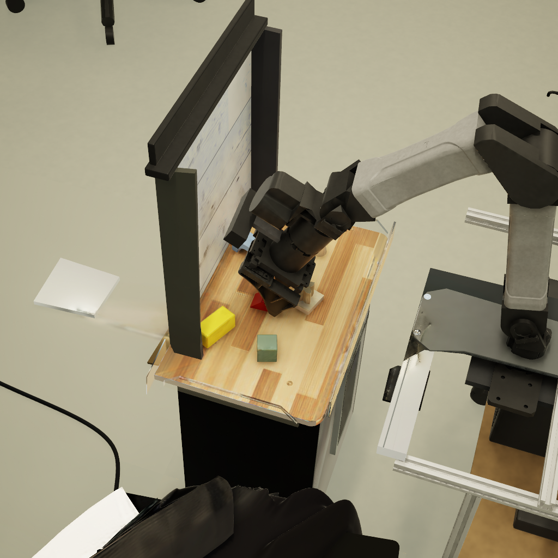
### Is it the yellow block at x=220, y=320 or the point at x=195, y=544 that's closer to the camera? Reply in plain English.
In the depth comparison of the yellow block at x=220, y=320 and the point at x=195, y=544, the closer one is the point at x=195, y=544.

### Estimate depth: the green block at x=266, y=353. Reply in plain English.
Seen from the camera, the green block at x=266, y=353 lies at a depth of 1.32 m.

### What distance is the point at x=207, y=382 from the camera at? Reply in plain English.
The point at x=207, y=382 lies at roughly 1.31 m from the camera.

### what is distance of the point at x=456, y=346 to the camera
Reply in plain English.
The point at x=456, y=346 sits 1.33 m from the camera.

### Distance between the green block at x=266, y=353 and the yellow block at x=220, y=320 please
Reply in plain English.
From the green block at x=266, y=353 to the yellow block at x=220, y=320 it is 0.09 m.

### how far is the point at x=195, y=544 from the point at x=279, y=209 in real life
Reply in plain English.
The point at x=195, y=544 lies at a distance from the point at x=279, y=209 of about 0.45 m.

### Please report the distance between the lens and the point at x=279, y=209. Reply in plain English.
In this image, the depth of the point at x=279, y=209 is roughly 1.22 m.

